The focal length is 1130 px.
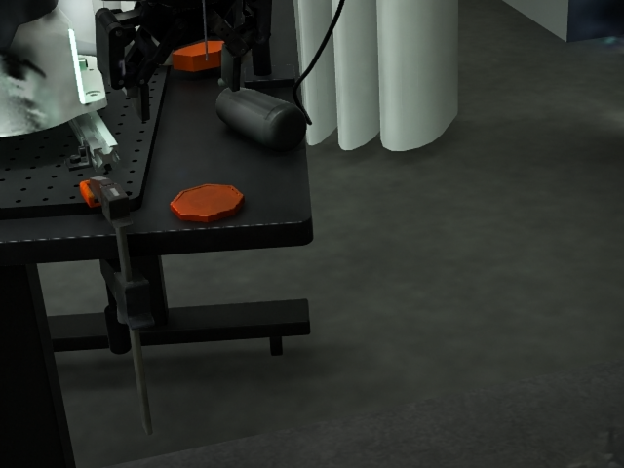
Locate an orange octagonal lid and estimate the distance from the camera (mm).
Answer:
(211, 203), 1045 mm

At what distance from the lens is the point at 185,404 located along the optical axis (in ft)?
7.07

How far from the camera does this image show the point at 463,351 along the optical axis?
88.97 inches

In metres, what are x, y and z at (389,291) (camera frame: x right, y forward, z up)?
(0.170, 2.483, -0.125)

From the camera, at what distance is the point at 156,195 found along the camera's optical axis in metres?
1.08

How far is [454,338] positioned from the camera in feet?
7.55

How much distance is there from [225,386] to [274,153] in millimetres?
1117

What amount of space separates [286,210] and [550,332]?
1.38m

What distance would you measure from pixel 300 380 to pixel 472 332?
1.240 feet

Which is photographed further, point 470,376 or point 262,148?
point 470,376

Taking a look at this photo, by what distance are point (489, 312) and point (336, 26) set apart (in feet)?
2.97

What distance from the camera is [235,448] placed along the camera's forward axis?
2028 mm

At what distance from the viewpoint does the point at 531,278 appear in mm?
2497

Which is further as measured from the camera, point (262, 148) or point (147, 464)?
point (147, 464)

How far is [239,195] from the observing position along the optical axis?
1055 millimetres

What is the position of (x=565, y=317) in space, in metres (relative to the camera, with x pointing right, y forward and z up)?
(0.525, 2.350, -0.173)

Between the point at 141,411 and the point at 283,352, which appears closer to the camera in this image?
the point at 141,411

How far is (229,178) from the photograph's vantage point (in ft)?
3.63
